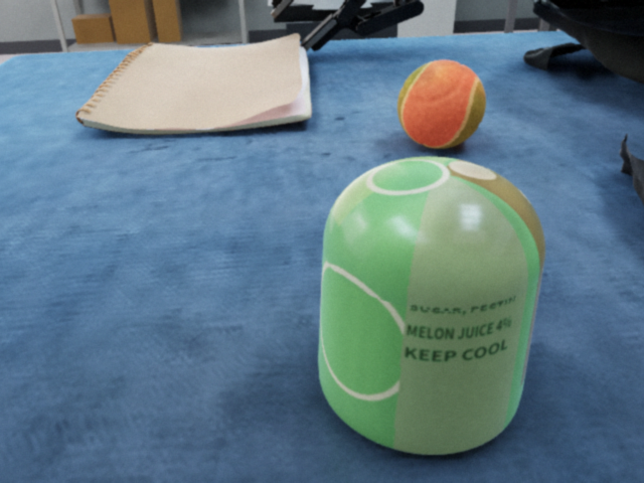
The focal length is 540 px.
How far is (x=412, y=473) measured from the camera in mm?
129

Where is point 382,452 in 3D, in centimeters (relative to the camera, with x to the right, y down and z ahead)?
(1.5, 5.2, 13.4)

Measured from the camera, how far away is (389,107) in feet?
1.21

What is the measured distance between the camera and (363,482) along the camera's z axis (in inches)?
5.00

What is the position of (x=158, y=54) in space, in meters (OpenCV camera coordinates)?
(-0.134, -0.153, 0.440)

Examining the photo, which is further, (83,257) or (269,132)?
(269,132)

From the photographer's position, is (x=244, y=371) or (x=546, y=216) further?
(x=546, y=216)

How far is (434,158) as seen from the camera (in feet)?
0.43

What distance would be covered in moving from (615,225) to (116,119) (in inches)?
10.85

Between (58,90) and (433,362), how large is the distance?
1.359 ft

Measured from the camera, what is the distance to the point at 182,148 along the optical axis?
312 mm

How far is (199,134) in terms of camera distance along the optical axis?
33.2 centimetres

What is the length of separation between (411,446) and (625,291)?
10.7cm

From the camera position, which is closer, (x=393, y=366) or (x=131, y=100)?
(x=393, y=366)

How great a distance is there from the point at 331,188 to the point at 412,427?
153mm

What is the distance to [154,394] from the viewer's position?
151 millimetres

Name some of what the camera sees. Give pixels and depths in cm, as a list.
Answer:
- green patterned container (425, 367): 11.8 cm
- spiral notebook (168, 86): 37.2 cm

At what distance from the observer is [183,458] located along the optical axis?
5.23 inches
